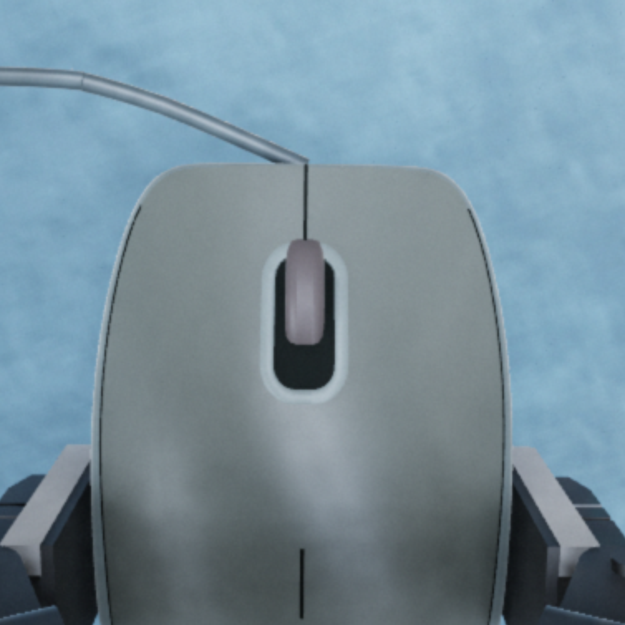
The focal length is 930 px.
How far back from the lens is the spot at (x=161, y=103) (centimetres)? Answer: 13.2 centimetres from the camera.
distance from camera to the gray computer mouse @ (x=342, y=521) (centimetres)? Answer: Its depth is about 12.1 centimetres.
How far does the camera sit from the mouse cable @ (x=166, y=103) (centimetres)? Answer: Maybe 13.2 centimetres.
